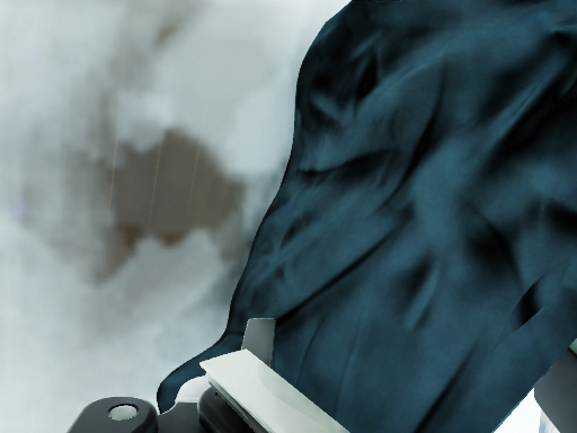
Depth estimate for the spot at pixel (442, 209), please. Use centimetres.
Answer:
15.1 cm.
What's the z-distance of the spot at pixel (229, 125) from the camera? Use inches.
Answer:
7.0 in.
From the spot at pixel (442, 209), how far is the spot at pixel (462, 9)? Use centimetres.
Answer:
5.4 cm.
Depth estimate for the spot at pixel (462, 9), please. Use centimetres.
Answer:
16.2 cm.
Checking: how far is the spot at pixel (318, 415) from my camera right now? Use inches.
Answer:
3.8 in.
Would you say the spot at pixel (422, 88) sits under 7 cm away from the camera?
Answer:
Nope.
